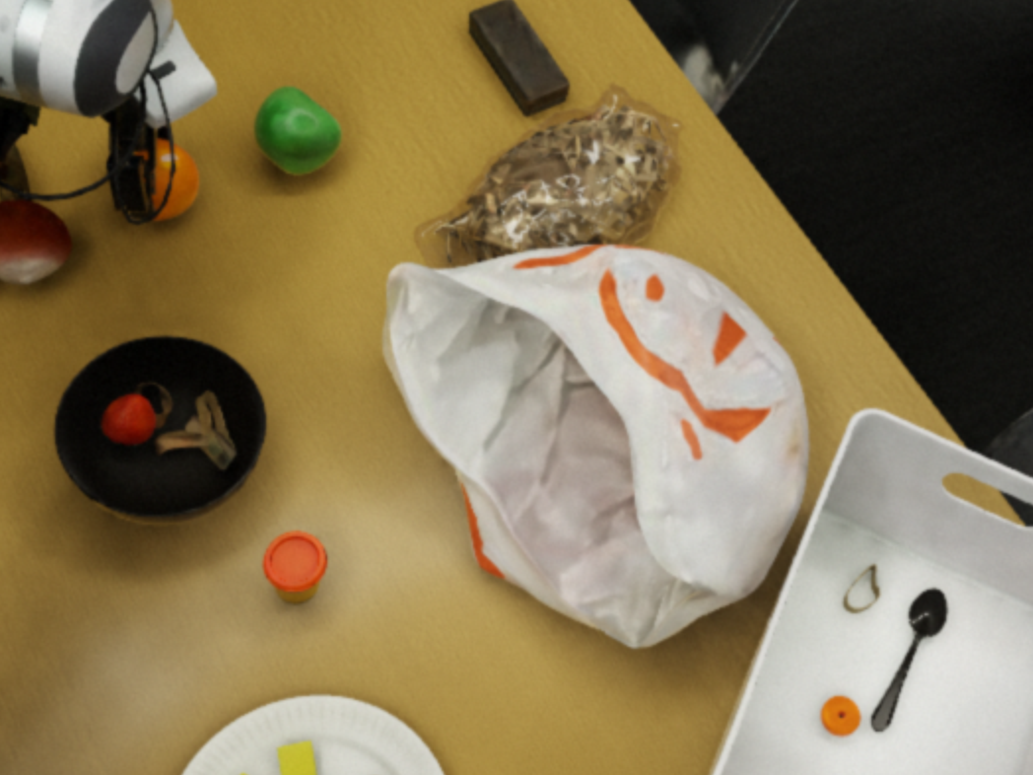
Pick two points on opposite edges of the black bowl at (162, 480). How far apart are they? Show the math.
Actual span ≈ 17.1 cm
Opposite edges: (55, 429), (266, 429)
Span in the image = 266 − 55 = 211 px
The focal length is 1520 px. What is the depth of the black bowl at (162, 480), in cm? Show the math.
Depth = focal length × actual span ÷ span in the image = 1520 × 17.1 ÷ 211 = 123.2 cm
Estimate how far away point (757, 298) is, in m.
1.51
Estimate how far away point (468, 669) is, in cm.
129.1
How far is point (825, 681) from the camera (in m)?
1.34
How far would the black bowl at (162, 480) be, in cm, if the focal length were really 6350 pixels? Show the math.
Depth = focal length × actual span ÷ span in the image = 6350 × 17.1 ÷ 211 = 514.6 cm
